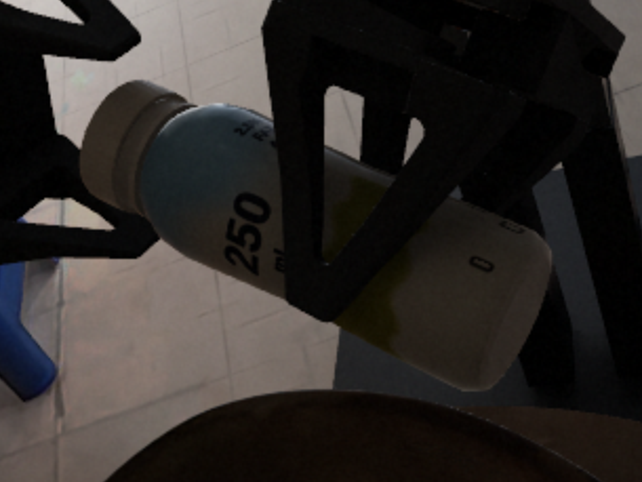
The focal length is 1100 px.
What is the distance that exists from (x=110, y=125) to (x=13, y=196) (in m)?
0.083

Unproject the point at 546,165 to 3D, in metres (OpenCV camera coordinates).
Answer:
(0.065, -0.022, 0.322)

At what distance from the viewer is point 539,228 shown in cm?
113.4

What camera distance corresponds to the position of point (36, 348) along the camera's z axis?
6.003 ft

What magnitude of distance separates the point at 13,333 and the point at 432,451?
145.7 centimetres

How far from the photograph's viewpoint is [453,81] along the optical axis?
0.256m

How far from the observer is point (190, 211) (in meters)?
0.311

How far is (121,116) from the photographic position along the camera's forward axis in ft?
1.076

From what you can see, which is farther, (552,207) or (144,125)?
(552,207)

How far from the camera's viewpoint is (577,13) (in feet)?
0.918

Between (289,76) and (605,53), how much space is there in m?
0.106

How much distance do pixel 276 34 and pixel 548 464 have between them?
19.2 cm

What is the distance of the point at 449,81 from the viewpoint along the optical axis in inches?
10.09

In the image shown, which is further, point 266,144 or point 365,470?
point 365,470

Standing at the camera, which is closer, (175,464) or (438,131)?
(438,131)

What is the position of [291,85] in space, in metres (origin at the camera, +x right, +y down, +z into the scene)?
(-0.008, -0.040, 0.280)

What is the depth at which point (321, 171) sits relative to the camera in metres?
0.293

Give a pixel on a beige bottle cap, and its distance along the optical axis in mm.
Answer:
(112, 127), 327 mm
